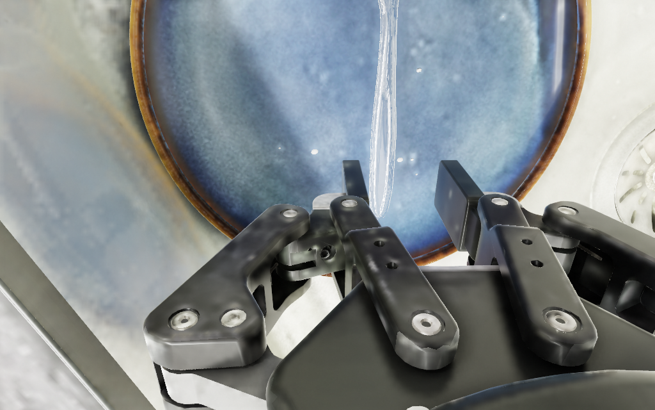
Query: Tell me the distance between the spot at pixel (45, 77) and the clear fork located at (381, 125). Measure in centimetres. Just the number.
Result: 14.4
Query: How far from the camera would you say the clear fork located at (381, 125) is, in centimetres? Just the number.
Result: 20.6
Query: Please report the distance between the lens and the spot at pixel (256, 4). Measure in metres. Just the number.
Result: 0.194
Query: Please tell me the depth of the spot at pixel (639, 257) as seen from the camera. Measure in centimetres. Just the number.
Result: 10.1
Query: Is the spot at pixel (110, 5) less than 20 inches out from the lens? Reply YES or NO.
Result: YES
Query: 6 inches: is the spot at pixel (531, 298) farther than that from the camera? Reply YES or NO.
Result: NO
